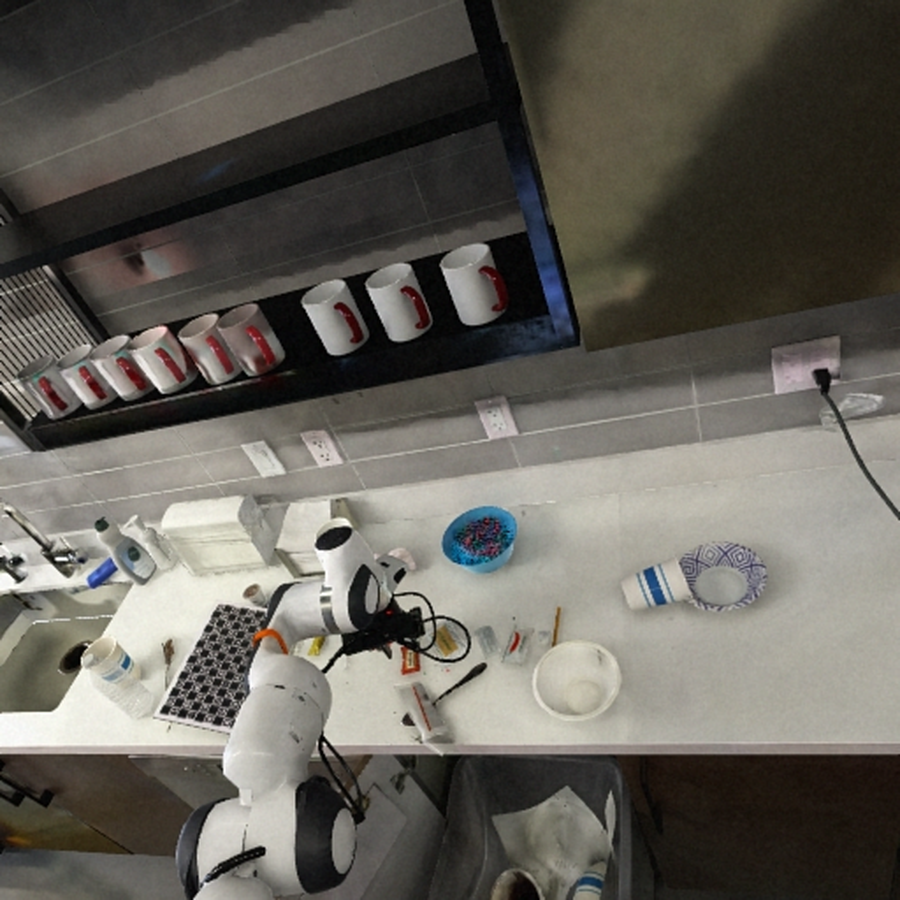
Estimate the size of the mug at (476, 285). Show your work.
Real size ≈ 11.9 cm
Edges: (461, 246), (490, 321)
Apparent size = √((490 - 461)² + (321 - 246)²) = 80 px
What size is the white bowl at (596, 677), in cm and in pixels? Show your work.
Real size ≈ 15.4 cm
Edges: (533, 680), (621, 680)
Apparent size = 621 - 533 = 88 px
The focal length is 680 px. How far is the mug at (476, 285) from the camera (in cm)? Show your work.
Distance = focal length · real size / apparent size = 680 · 11.9 / 80 = 101.2 cm
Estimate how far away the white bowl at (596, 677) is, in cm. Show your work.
Distance = focal length · real size / apparent size = 680 · 15.4 / 88 = 119.0 cm
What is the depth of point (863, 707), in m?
1.066
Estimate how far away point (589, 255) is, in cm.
87.1
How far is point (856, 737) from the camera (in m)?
1.038
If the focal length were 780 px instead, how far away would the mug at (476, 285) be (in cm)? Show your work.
Distance = focal length · real size / apparent size = 780 · 11.9 / 80 = 116.0 cm
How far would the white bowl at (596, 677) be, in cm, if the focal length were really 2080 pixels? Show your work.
Distance = focal length · real size / apparent size = 2080 · 15.4 / 88 = 364.0 cm
